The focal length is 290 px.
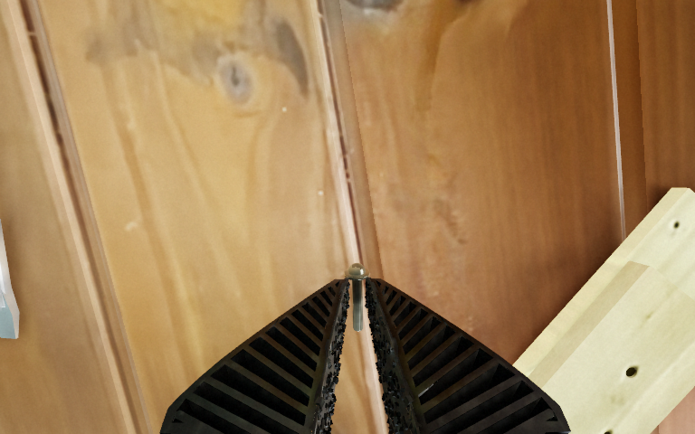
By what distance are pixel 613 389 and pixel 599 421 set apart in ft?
0.051

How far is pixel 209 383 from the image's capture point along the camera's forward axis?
0.055 metres

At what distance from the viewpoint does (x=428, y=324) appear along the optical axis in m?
0.070

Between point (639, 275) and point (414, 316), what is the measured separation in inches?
4.43

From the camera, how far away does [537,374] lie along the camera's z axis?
0.128 meters

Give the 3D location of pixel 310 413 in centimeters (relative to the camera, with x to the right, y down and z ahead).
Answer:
(-0.6, 3.4, 5.0)

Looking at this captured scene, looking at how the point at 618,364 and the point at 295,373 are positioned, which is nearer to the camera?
the point at 295,373

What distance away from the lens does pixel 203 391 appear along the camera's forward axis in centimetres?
5.6

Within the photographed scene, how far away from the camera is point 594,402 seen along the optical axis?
12.4 cm

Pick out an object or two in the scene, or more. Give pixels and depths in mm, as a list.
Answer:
- small silver screw [355,270]: 88 mm

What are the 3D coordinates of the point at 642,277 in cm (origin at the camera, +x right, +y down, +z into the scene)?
(11.9, 2.4, 11.8)

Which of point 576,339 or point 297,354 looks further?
point 576,339

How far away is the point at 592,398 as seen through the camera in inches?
4.87

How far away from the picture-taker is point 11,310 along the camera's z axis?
0.423ft

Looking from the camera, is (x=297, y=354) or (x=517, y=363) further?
(x=517, y=363)

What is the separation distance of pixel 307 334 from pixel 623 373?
0.143 metres

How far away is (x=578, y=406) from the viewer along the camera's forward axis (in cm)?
12.4

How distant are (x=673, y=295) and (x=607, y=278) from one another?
0.022 meters
